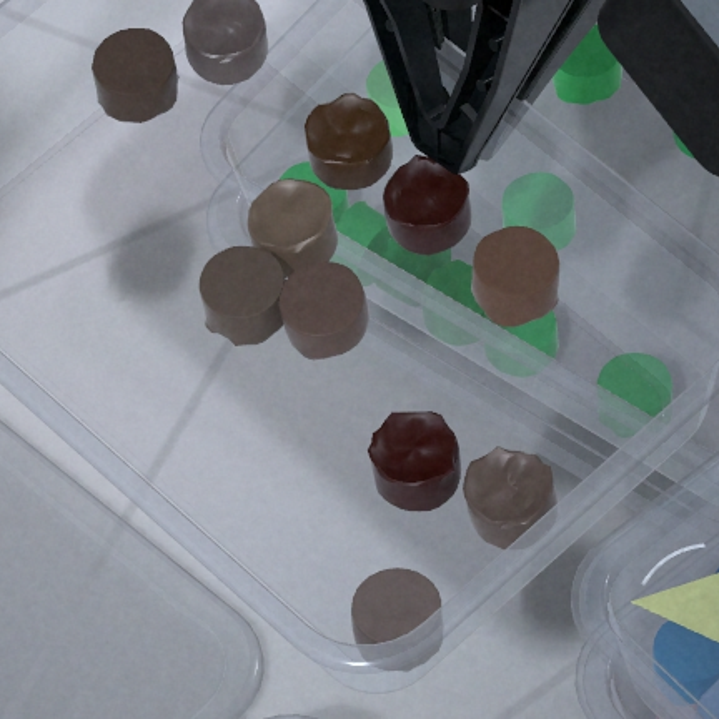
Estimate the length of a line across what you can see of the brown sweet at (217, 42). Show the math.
True span ≈ 1.8 cm
Edges: (185, 42), (267, 42)
Span in pixels = 267 − 185 = 82 px
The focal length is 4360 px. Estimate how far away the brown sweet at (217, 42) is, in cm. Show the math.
Depth = focal length × true span ÷ span in pixels = 4360 × 1.8 ÷ 82 = 95.7 cm
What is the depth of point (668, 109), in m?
0.791
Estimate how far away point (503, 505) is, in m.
0.852
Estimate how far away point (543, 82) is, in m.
0.874
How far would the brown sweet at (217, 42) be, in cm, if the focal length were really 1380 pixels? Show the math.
Depth = focal length × true span ÷ span in pixels = 1380 × 1.8 ÷ 82 = 30.3 cm
